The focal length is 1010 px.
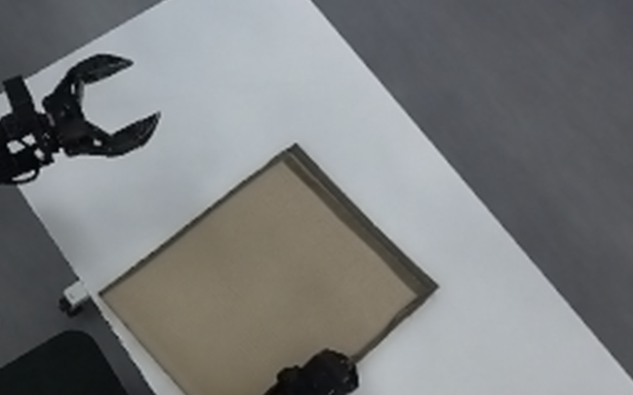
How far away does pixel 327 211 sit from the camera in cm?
160.2

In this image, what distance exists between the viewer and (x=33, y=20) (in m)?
2.672

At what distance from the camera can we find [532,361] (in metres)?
1.523

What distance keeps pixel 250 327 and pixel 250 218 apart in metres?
0.179

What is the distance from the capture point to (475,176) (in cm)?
254.9

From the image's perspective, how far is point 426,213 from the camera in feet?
5.300

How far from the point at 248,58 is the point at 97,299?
489 mm

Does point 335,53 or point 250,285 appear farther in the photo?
point 335,53

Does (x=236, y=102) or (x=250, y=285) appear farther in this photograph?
(x=236, y=102)

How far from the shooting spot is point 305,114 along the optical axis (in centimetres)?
167.8

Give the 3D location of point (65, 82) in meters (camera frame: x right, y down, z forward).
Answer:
(-0.362, -0.166, 1.450)

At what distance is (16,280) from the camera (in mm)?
2356

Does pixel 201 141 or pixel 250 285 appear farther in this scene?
pixel 201 141

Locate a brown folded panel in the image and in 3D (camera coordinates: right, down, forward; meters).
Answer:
[278,260], at (-0.059, 0.097, 1.562)

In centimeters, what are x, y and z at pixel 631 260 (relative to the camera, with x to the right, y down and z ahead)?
(74.5, 15.2, 247.7)

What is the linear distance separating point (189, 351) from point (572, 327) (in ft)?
1.890

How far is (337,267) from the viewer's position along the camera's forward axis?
1.562 m

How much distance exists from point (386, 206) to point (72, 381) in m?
0.750
